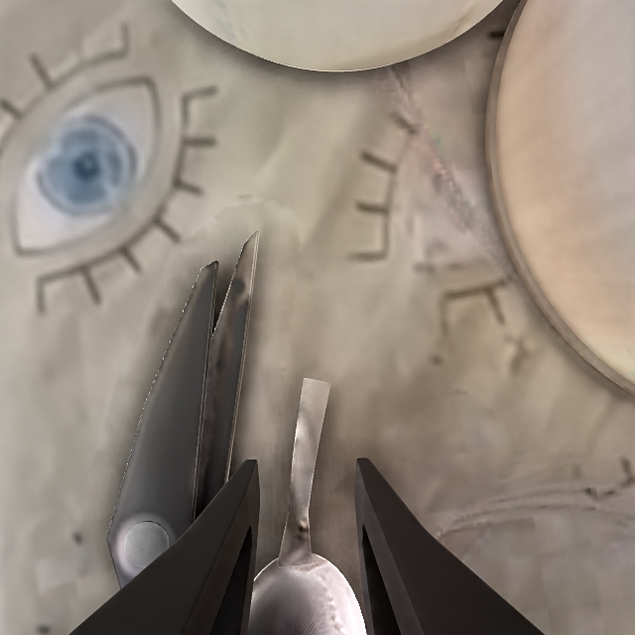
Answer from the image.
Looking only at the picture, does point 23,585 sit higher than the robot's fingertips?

no

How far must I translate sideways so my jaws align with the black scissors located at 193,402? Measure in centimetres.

left by 3.0 cm

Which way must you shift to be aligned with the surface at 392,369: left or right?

right

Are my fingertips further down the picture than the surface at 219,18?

yes

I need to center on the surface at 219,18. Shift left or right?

left

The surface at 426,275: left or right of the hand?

right

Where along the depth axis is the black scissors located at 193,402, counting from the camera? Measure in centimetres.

11.3 cm

